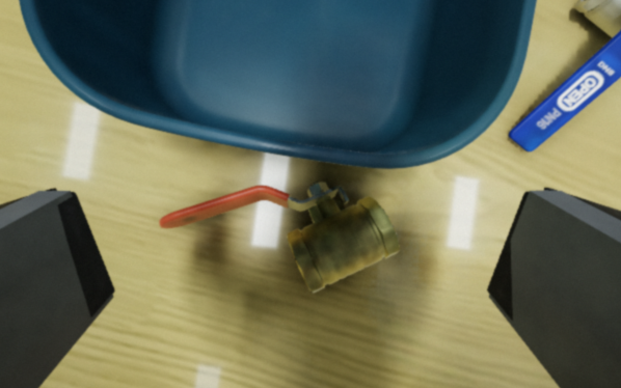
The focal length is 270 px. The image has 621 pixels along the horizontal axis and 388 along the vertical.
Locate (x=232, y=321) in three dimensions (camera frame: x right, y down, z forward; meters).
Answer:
(-0.043, 0.069, 0.149)

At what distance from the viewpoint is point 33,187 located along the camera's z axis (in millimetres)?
143

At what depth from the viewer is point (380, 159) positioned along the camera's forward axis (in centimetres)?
8.7

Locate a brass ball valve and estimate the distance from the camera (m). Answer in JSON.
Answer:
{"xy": [359, 230], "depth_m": 0.123}

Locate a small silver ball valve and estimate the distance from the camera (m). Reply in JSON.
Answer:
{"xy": [602, 1], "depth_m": 0.147}

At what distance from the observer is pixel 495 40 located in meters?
0.100

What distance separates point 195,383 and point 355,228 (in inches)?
4.81

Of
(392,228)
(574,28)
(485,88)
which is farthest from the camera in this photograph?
(574,28)

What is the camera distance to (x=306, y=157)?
8.6 centimetres

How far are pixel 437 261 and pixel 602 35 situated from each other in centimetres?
16.8

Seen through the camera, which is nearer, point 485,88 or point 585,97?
point 485,88

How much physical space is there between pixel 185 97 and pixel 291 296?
0.405ft

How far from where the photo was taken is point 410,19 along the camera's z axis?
6.09 inches

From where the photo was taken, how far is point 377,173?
15.5cm

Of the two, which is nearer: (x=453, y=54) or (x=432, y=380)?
(x=453, y=54)

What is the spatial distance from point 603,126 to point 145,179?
0.266 meters

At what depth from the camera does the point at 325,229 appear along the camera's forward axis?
0.126m

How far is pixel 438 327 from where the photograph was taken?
156 mm

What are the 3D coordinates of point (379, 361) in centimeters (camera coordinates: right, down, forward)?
(3.8, 9.4, 15.3)
